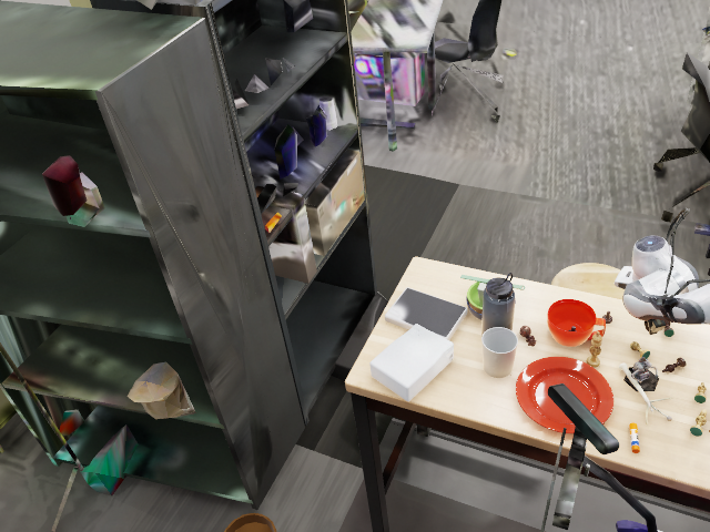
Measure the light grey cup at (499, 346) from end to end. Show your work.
True size: about 14.3 cm
Opposite edges: (499, 327), (499, 377)
Size in pixels = 377 - 327 = 50 px
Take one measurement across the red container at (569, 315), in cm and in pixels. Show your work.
True size: about 16.3 cm
Opposite edges: (547, 323), (605, 323)
Size in pixels = 605 - 547 = 58 px
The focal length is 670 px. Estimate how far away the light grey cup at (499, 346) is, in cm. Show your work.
Distance from the camera = focal length * true size / size in pixels = 670 * 14.3 / 50 = 191.6 cm
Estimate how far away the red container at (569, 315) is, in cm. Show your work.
Distance from the camera = focal length * true size / size in pixels = 670 * 16.3 / 58 = 188.3 cm
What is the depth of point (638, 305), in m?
1.619
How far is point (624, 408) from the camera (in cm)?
180.4
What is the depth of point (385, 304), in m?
3.426
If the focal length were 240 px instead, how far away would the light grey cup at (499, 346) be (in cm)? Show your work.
Distance from the camera = focal length * true size / size in pixels = 240 * 14.3 / 50 = 68.6 cm
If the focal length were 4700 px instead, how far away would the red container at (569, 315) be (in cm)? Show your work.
Distance from the camera = focal length * true size / size in pixels = 4700 * 16.3 / 58 = 1320.9 cm
